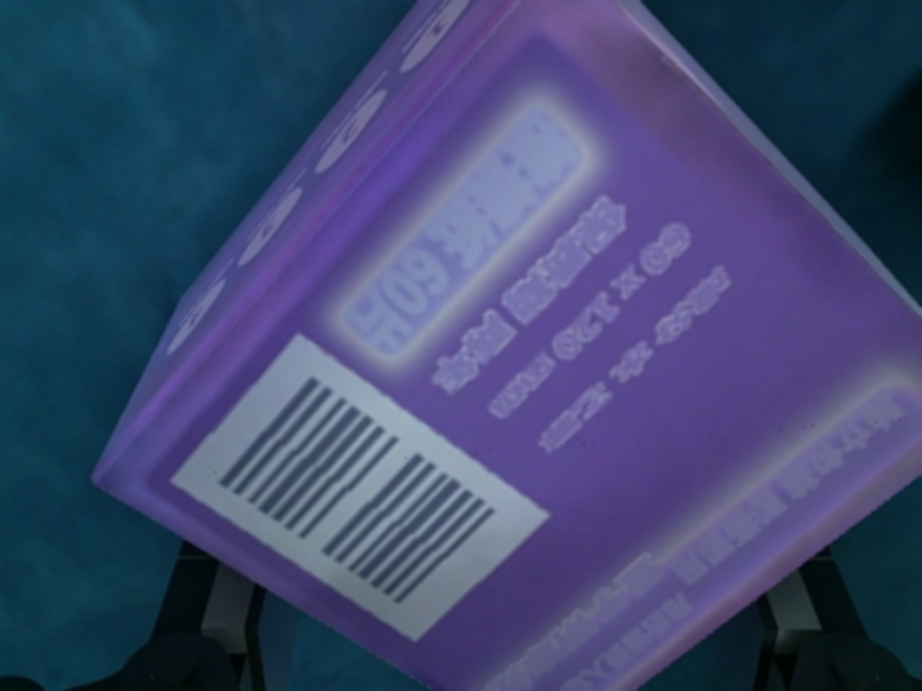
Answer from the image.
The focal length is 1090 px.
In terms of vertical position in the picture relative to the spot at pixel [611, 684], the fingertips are further up.
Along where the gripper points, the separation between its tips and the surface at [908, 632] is 1 cm.
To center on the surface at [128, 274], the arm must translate left.
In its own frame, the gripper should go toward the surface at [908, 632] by 7 cm right and 4 cm down.
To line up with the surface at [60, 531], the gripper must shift left.
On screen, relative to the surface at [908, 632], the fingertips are higher.
